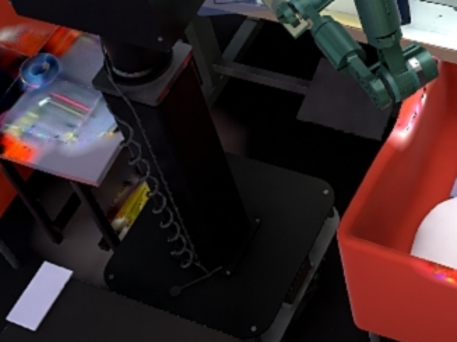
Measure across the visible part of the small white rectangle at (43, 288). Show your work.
Real span: about 16.6 cm
Opposite edges: (20, 324), (59, 266)
Span in the image = sqrt((59 - 20)^2 + (324 - 266)^2) = 70 px
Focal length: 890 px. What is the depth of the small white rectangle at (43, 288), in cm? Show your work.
Distance = focal length * real span / span in the image = 890 * 16.6 / 70 = 211.1 cm
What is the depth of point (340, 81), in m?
2.745
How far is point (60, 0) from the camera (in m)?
1.486
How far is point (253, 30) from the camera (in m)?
3.104
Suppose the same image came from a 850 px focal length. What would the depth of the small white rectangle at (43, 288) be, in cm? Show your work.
Distance = focal length * real span / span in the image = 850 * 16.6 / 70 = 201.6 cm
